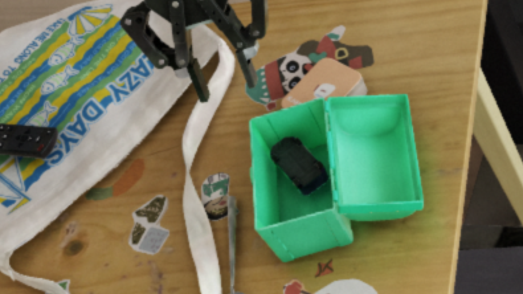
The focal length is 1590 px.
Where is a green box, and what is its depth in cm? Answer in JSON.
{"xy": [356, 167], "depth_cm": 149.4}
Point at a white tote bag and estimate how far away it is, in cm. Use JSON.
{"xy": [88, 89], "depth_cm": 170.8}
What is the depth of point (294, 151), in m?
1.517
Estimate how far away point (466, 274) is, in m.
2.047
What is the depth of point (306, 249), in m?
1.459
